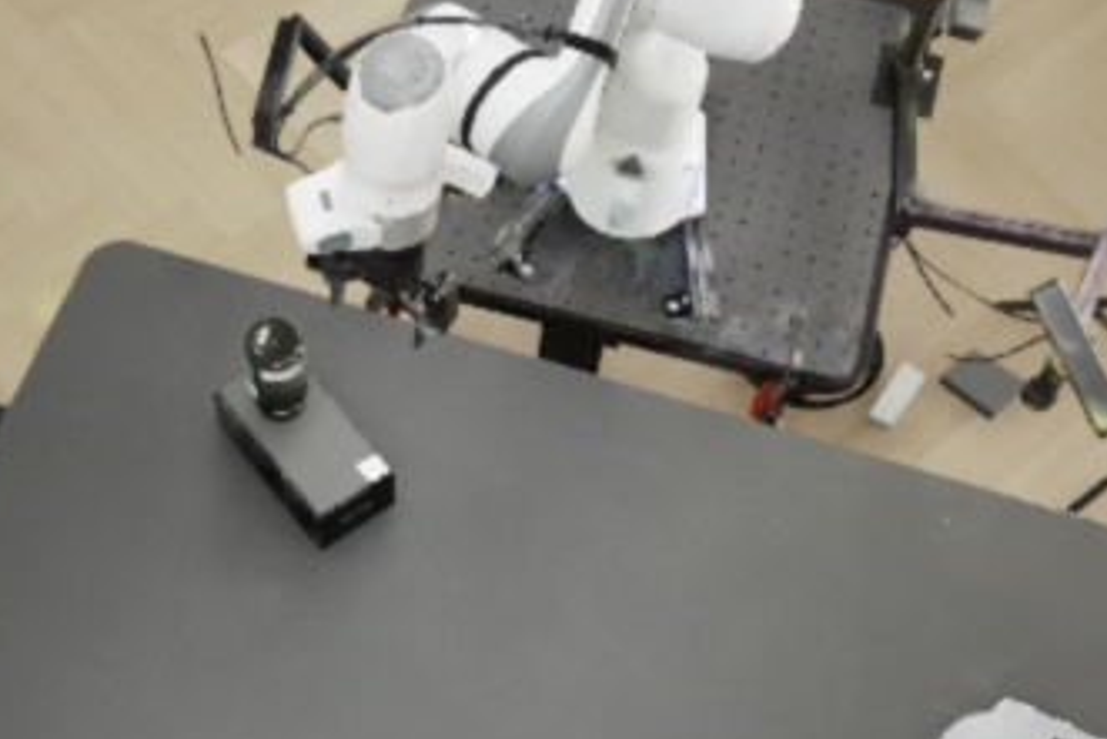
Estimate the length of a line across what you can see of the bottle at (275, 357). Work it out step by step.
Physical span ≈ 9.9 cm
Edges: (275, 317), (275, 410)
Span in the image = 410 - 317 = 93 px
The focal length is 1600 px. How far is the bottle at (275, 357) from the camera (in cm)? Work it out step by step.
Depth = focal length · physical span / span in the image = 1600 · 9.9 / 93 = 170.3 cm
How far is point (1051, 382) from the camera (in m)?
1.756
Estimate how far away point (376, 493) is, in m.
1.727
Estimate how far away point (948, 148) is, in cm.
296.3
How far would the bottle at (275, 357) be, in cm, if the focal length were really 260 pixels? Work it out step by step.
Depth = focal length · physical span / span in the image = 260 · 9.9 / 93 = 27.7 cm
